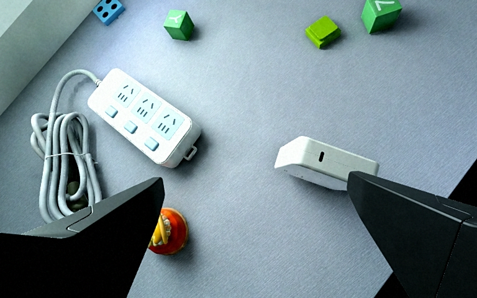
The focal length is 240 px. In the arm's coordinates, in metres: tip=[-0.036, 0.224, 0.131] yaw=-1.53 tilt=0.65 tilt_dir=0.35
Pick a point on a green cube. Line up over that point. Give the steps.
Green cube: at (373, 12)
Going straight down, the gripper lands at: (280, 200)
Offset right in the picture: about 0.125 m
Offset up in the picture: about 0.207 m
Picture right, in the arm's axes = (cos(yaw), sin(yaw)) = (cos(-1.53), sin(-1.53)) = (0.041, -0.999)
Picture up, in the arm's axes = (-sin(yaw), cos(yaw)) = (0.999, 0.041)
Move = offset right * picture right + offset up * picture up = 0.125 * (0.041, -0.999) + 0.207 * (0.999, 0.041) = (0.212, -0.116) m
Goal = tip + move = (-0.036, 0.224) + (0.212, -0.116) = (0.176, 0.108) m
Length of the move = sqrt(0.212^2 + (-0.116)^2) = 0.242 m
Lined up before the move (within 0.02 m)? 0.242 >= 0.02, so no
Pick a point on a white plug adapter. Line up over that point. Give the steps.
White plug adapter: at (313, 153)
Going straight down, the gripper lands at: (280, 200)
Offset right in the picture: about 0.034 m
Offset up in the picture: about 0.032 m
Picture right, in the arm's axes = (cos(yaw), sin(yaw)) = (cos(-1.53), sin(-1.53)) = (0.041, -0.999)
Picture up, in the arm's axes = (-sin(yaw), cos(yaw)) = (0.999, 0.041)
Move = offset right * picture right + offset up * picture up = 0.034 * (0.041, -0.999) + 0.032 * (0.999, 0.041) = (0.033, -0.033) m
Goal = tip + move = (-0.036, 0.224) + (0.033, -0.033) = (-0.003, 0.191) m
Length of the move = sqrt(0.033^2 + (-0.033)^2) = 0.047 m
Lined up before the move (within 0.02 m)? 0.047 >= 0.02, so no
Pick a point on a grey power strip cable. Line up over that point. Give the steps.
Grey power strip cable: at (79, 72)
Going straight down, the gripper lands at: (280, 200)
Offset right in the picture: about -0.300 m
Offset up in the picture: about 0.211 m
Picture right, in the arm's axes = (cos(yaw), sin(yaw)) = (cos(-1.53), sin(-1.53)) = (0.041, -0.999)
Picture up, in the arm's axes = (-sin(yaw), cos(yaw)) = (0.999, 0.041)
Move = offset right * picture right + offset up * picture up = -0.300 * (0.041, -0.999) + 0.211 * (0.999, 0.041) = (0.198, 0.308) m
Goal = tip + move = (-0.036, 0.224) + (0.198, 0.308) = (0.162, 0.532) m
Length of the move = sqrt(0.198^2 + 0.308^2) = 0.366 m
Lined up before the move (within 0.02 m)? 0.366 >= 0.02, so no
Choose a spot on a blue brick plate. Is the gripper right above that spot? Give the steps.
Blue brick plate: at (113, 10)
Going straight down, the gripper lands at: (280, 200)
Offset right in the picture: about -0.257 m
Offset up in the picture: about 0.331 m
Picture right, in the arm's axes = (cos(yaw), sin(yaw)) = (cos(-1.53), sin(-1.53)) = (0.041, -0.999)
Picture up, in the arm's axes = (-sin(yaw), cos(yaw)) = (0.999, 0.041)
Move = offset right * picture right + offset up * picture up = -0.257 * (0.041, -0.999) + 0.331 * (0.999, 0.041) = (0.320, 0.270) m
Goal = tip + move = (-0.036, 0.224) + (0.320, 0.270) = (0.284, 0.494) m
Length of the move = sqrt(0.320^2 + 0.270^2) = 0.419 m
Lined up (within 0.02 m)? 0.419 >= 0.02, so no
